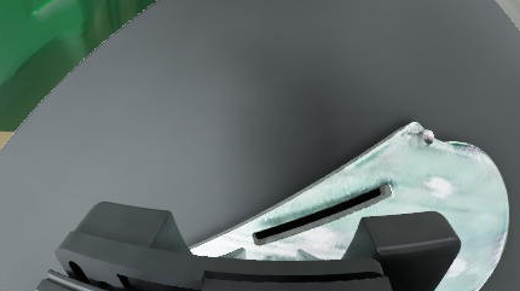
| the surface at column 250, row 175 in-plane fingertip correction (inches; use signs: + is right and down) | -0.6, -0.6 |
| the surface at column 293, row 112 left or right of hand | right |
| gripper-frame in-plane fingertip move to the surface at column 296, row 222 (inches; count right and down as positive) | 0.7, 0.5 |
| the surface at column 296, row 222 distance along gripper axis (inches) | 1.6 |
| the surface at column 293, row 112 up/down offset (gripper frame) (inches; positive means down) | -2.2 |
